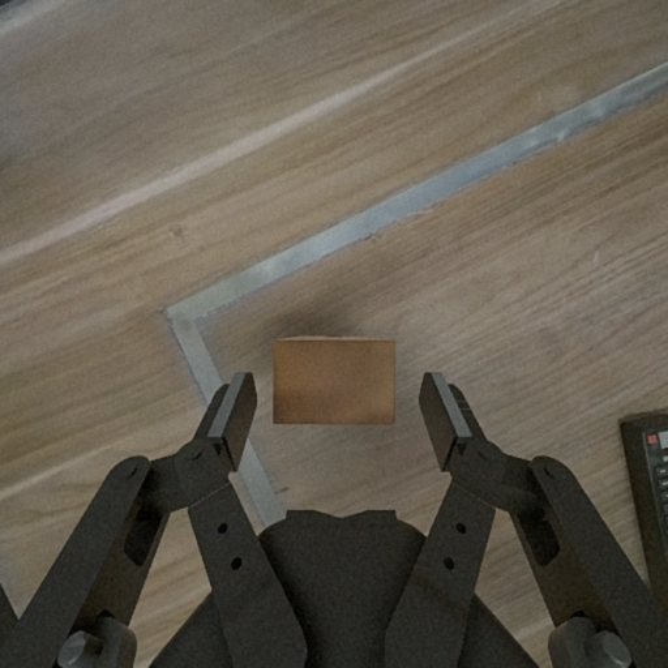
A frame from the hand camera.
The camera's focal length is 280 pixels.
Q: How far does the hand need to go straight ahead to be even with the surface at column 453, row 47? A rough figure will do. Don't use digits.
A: twenty-one centimetres
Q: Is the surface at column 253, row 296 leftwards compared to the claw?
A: yep
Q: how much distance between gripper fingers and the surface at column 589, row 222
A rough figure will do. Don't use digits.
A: twenty-five centimetres
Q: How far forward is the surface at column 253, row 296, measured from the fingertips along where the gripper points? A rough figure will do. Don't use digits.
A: ten centimetres
